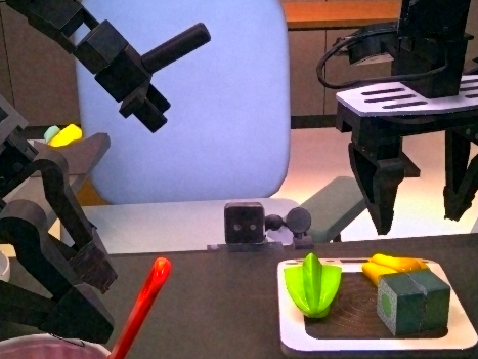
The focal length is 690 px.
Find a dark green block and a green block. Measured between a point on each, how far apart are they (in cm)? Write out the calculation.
Dark green block: at (440, 289), depth ≈ 53.8 cm
Green block: at (393, 294), depth ≈ 53.5 cm
Gap across the image ≈ 3.7 cm
Depth gap = 53.8 − 53.5 = 0.3 cm
Straight-line distance = √(gap across the image² + depth gap²) = √(3.7² + 0.3²) = 3.7 cm
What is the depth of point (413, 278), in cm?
55.4
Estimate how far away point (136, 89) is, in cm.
78.4
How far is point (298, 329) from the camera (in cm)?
55.5
